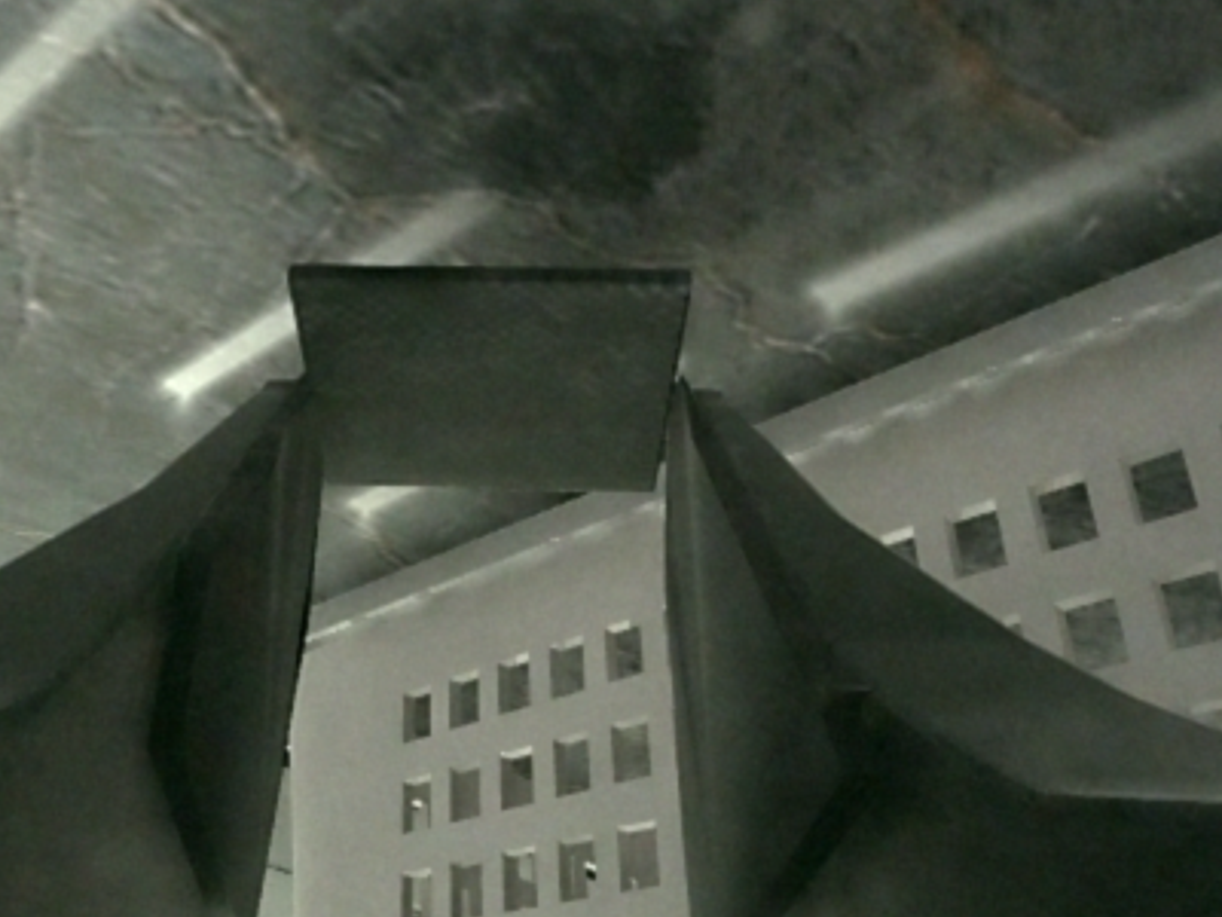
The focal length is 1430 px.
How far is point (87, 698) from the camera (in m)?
0.079
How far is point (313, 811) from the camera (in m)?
0.237
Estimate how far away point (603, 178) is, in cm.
14.7
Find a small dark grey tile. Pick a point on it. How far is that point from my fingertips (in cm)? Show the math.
Where the fingertips would meet: at (490, 370), depth ≈ 14.2 cm
Small dark grey tile: at (459, 371), depth ≈ 13.9 cm
Ahead = object depth − fingertip depth = 13.9 − 14.2 = -0.3 cm
Right of the fingertips ≈ -0.3 cm
Down from the fingertips ≈ 0.0 cm
Total distance = √(ahead² + right² + down²) = √((-0.3)² + (-0.3)² + 0.0²) = 0.4 cm
